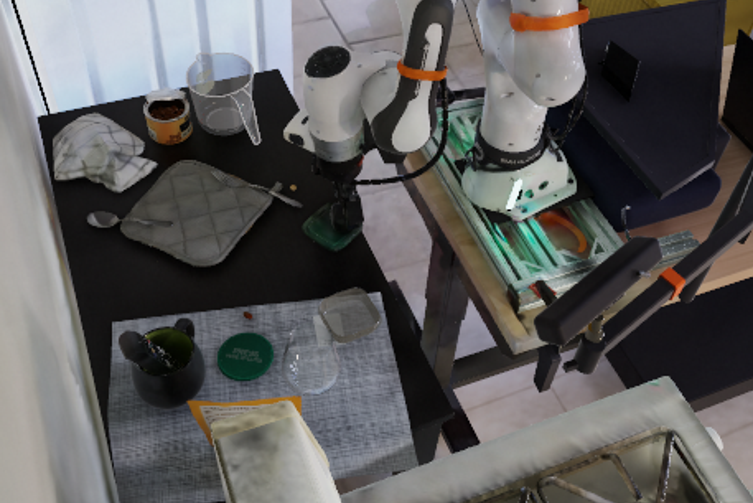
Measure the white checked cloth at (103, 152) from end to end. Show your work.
Real size ≈ 20.6 cm
Endpoints: (52, 141), (156, 164)
Size in pixels = √((156 − 52)² + (164 − 141)²) = 107 px
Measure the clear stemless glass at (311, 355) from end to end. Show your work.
Real size ≈ 11.0 cm
Endpoints: (311, 322), (311, 395)
Size in pixels = 395 − 322 = 73 px
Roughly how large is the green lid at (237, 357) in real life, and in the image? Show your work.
Real size ≈ 8.7 cm
Endpoints: (217, 357), (273, 357)
Size in pixels = 273 − 217 = 56 px
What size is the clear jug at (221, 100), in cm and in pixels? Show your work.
Real size ≈ 16.5 cm
Endpoints: (217, 52), (225, 135)
Size in pixels = √((225 − 217)² + (135 − 52)²) = 83 px
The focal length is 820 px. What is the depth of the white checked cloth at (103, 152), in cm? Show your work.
Distance from the camera = focal length × real size ÷ size in pixels = 820 × 20.6 ÷ 107 = 157.9 cm
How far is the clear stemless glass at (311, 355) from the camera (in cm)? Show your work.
Distance from the camera = focal length × real size ÷ size in pixels = 820 × 11.0 ÷ 73 = 123.6 cm
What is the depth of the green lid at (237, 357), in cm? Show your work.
Distance from the camera = focal length × real size ÷ size in pixels = 820 × 8.7 ÷ 56 = 127.4 cm
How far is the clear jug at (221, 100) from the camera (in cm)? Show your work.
Distance from the camera = focal length × real size ÷ size in pixels = 820 × 16.5 ÷ 83 = 163.0 cm
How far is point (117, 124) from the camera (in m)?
1.598
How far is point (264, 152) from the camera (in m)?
1.628
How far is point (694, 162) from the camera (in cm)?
152.5
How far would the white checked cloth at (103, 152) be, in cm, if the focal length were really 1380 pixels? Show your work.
Distance from the camera = focal length × real size ÷ size in pixels = 1380 × 20.6 ÷ 107 = 265.7 cm
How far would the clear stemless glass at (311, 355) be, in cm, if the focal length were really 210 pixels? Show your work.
Distance from the camera = focal length × real size ÷ size in pixels = 210 × 11.0 ÷ 73 = 31.6 cm
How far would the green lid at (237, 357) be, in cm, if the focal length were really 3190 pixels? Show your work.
Distance from the camera = focal length × real size ÷ size in pixels = 3190 × 8.7 ÷ 56 = 495.6 cm
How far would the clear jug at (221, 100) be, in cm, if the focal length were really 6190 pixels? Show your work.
Distance from the camera = focal length × real size ÷ size in pixels = 6190 × 16.5 ÷ 83 = 1230.5 cm
